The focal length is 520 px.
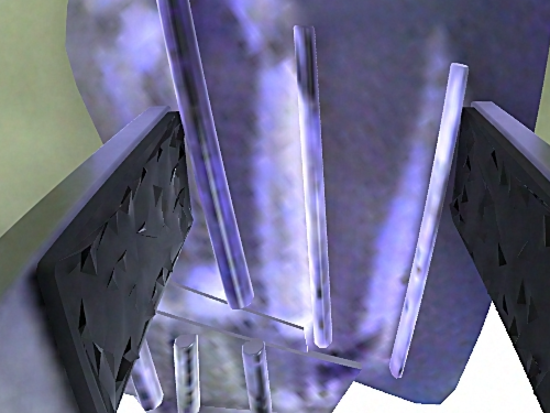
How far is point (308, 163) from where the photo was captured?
8.7 cm

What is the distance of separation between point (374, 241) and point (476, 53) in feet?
0.13

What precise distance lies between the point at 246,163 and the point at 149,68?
0.03 m

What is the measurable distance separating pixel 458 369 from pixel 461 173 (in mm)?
50

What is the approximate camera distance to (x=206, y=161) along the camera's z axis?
8.9 centimetres

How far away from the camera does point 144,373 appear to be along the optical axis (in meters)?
0.11

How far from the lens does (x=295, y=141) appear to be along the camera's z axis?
93mm

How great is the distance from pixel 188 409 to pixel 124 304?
5.9 centimetres

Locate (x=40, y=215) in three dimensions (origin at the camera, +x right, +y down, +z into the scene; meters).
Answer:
(-0.025, 0.001, 0.052)

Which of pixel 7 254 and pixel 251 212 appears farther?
pixel 251 212

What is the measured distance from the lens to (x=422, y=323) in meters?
0.11

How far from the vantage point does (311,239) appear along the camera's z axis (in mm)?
93

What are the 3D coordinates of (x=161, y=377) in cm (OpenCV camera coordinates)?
(-2.6, 3.9, 11.3)

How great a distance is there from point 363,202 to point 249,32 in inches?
1.47

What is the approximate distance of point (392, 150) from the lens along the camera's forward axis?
93mm

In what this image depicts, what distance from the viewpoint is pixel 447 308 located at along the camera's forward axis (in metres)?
0.10

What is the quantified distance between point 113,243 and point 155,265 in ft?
0.06

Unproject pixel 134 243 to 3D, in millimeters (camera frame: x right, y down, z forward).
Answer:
(-18, 5, 65)

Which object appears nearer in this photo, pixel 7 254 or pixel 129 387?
pixel 7 254

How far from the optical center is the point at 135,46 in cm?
8.9
